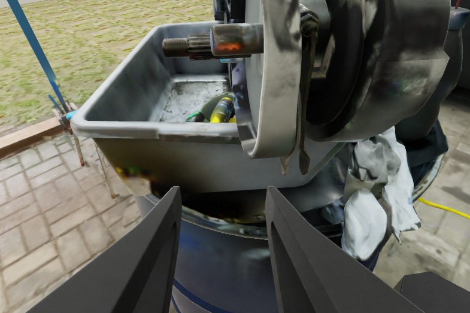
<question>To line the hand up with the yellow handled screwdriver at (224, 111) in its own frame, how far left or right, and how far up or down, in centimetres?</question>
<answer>right: 0.3, then down: 10.8</answer>
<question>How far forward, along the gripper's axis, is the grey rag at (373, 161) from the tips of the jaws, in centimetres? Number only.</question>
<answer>14.4</answer>
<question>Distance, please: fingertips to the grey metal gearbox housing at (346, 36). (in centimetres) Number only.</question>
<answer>10.0</answer>
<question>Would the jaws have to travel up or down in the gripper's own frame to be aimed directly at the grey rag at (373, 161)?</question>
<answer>down</answer>
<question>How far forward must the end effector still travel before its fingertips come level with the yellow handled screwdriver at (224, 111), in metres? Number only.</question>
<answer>0.297</answer>
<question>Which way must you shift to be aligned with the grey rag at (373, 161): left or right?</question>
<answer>right</answer>
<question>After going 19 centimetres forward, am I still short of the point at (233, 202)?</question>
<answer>no</answer>
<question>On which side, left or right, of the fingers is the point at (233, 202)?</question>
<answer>right</answer>
